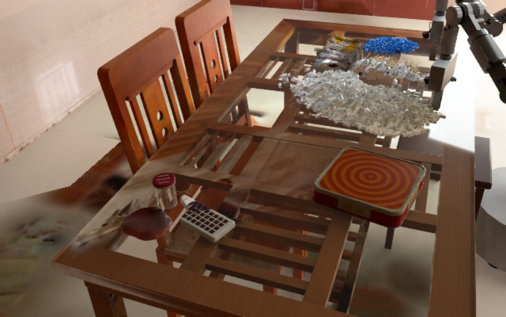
| the dark red pouch seen at (149, 226) physical width (m) | 0.13 |
| the dark red pouch seen at (149, 226)/the dining chair seen at (206, 19) farther from lens | dining chair |
